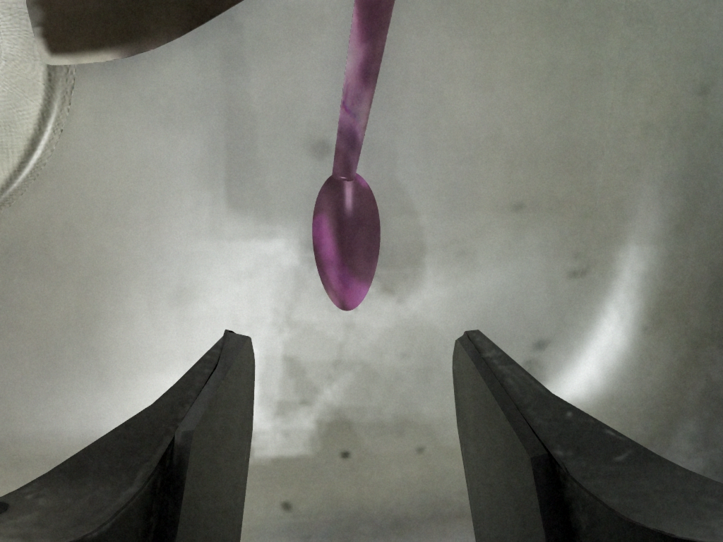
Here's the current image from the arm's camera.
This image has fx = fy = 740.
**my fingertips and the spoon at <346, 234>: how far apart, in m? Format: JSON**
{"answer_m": 0.063}

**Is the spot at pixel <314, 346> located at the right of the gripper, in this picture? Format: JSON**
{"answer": false}

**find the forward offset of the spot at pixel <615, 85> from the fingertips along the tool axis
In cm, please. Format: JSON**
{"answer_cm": 7.5}

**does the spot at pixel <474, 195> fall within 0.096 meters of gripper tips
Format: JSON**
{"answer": true}

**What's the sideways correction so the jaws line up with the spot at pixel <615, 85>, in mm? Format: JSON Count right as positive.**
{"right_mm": 71}

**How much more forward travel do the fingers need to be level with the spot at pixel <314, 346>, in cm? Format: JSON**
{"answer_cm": 3.7}

